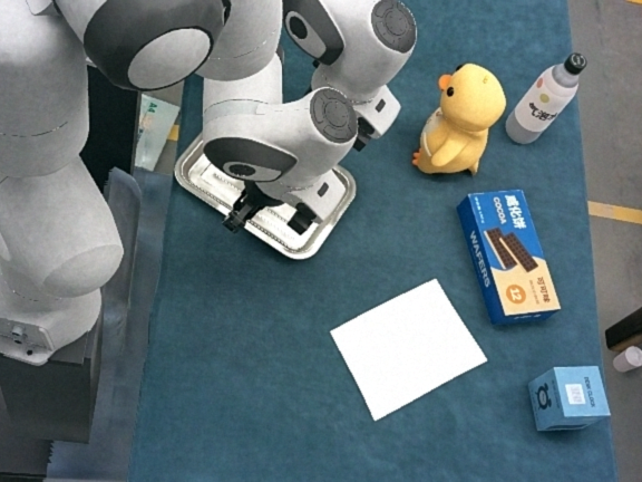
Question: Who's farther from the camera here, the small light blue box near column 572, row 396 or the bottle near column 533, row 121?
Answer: The bottle

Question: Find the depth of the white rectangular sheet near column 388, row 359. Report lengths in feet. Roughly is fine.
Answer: 4 feet

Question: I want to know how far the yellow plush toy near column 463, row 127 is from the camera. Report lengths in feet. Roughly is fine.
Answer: 4 feet

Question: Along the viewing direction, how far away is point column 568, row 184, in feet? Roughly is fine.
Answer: 5 feet

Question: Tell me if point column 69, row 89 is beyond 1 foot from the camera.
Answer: Yes

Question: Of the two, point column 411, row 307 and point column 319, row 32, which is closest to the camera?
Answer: Point column 319, row 32

